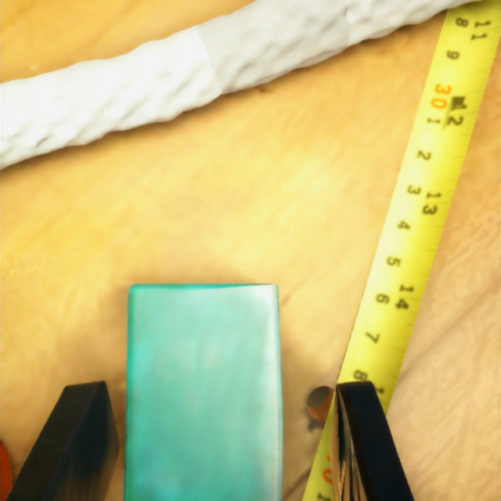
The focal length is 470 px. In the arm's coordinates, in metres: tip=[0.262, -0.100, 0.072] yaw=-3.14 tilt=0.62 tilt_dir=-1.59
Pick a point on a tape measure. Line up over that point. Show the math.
Tape measure: at (442, 88)
Going straight down, the gripper lands at: (227, 389)
Error right in the picture: about 0.058 m
Error up in the picture: about 0.079 m
Picture right, in the arm's axes = (cos(yaw), sin(yaw)) = (cos(-3.14), sin(-3.14)) = (-1.000, -0.002)
Picture up, in the arm's axes = (-sin(yaw), cos(yaw)) = (0.002, -1.000)
Move = error right * picture right + error up * picture up = 0.058 * (-1.000, -0.002) + 0.079 * (0.002, -1.000) = (-0.058, -0.079) m
Goal = tip + move = (0.262, -0.100) + (-0.058, -0.079) = (0.204, -0.179) m
Distance to move = sqrt((-0.058)^2 + (-0.079)^2) = 0.098 m
Lined up before the move (within 0.02 m)? 0.098 >= 0.02, so no
